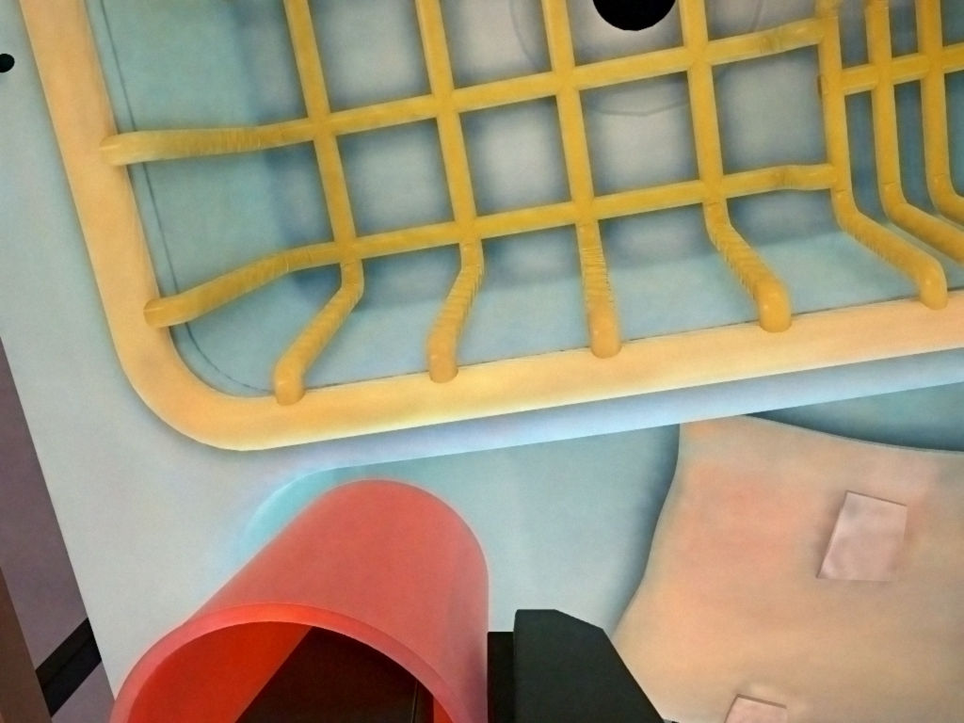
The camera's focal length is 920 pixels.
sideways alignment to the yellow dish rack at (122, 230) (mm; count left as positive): 52
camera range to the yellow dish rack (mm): 140
